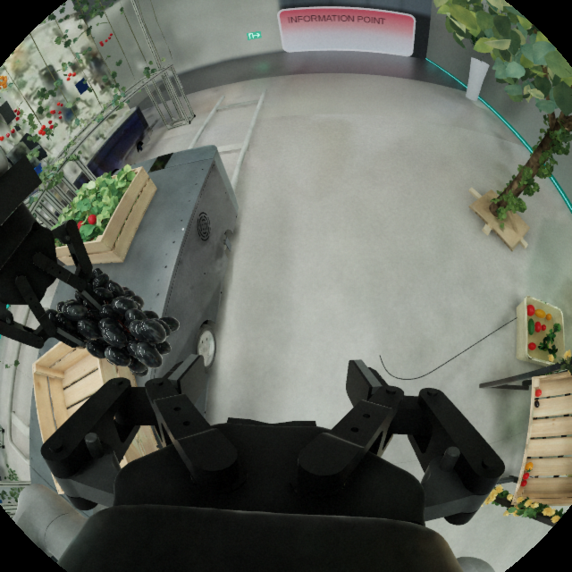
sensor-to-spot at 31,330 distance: 15.0 cm
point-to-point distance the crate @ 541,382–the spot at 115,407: 113.2 cm
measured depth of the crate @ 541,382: 50.9 cm
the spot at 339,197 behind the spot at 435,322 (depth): 39.2 cm
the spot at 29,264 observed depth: 13.6 cm
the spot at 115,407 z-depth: 7.2 cm
